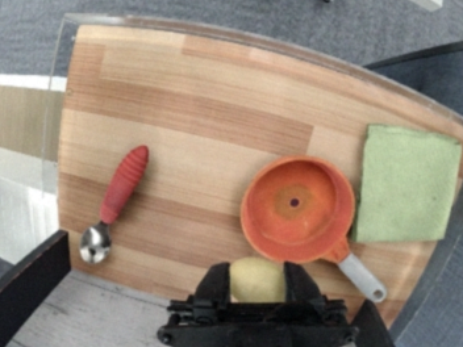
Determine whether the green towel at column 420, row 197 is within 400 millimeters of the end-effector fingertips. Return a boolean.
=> True
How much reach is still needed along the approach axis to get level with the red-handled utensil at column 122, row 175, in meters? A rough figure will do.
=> 0.04 meters
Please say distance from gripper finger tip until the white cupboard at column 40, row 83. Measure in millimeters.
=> 389 millimeters
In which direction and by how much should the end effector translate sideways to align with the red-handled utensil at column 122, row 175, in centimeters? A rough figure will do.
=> 11 centimeters to the left
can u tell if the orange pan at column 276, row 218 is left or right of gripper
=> Right
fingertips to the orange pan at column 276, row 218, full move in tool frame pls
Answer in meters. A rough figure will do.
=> 0.02 meters to the right, 0.02 meters up, 0.05 meters forward
